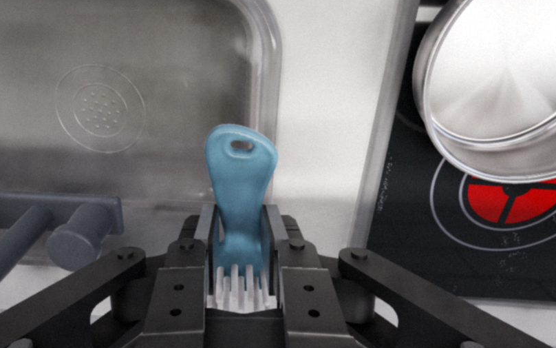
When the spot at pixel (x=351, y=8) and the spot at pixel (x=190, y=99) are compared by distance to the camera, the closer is the spot at pixel (x=351, y=8).
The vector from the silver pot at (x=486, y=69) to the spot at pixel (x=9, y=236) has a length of 255 millimeters.
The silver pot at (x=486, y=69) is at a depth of 180 millimeters.
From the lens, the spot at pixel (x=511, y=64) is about 180 millimeters away.
